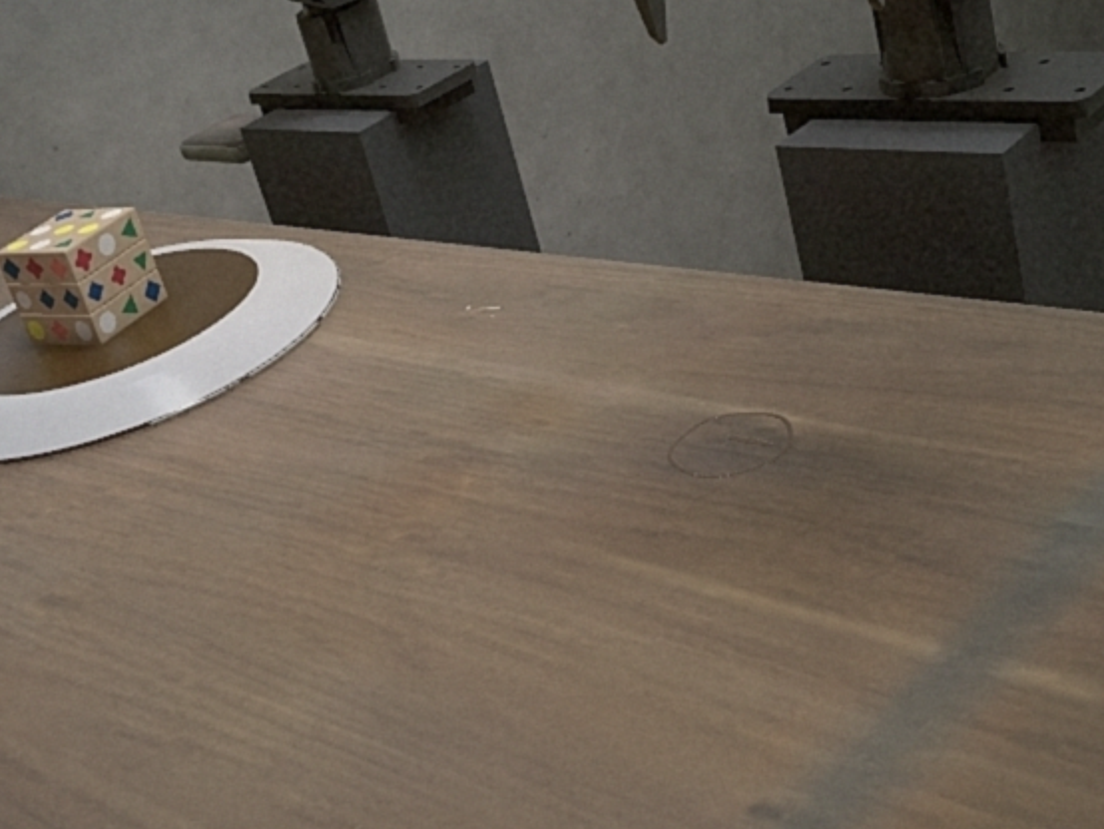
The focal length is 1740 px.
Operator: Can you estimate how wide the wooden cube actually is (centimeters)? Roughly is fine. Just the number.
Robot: 8
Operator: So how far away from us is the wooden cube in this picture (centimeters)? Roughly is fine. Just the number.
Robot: 93
